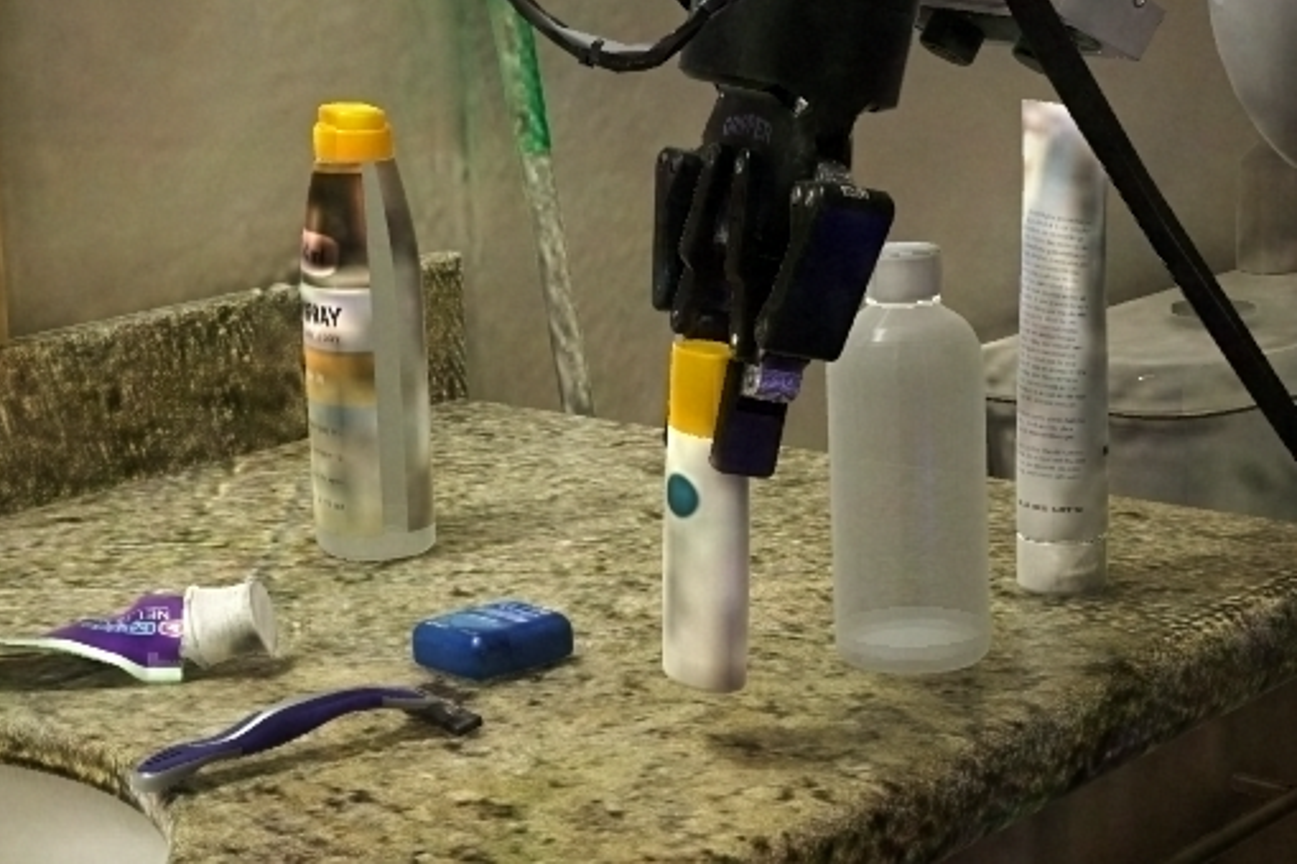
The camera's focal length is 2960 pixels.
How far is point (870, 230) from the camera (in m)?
0.929
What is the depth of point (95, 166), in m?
1.433
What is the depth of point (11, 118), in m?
1.392
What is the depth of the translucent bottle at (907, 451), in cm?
108.6
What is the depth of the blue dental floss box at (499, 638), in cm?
111.7
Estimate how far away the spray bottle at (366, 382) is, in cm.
128.0
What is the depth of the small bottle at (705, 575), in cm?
100.2
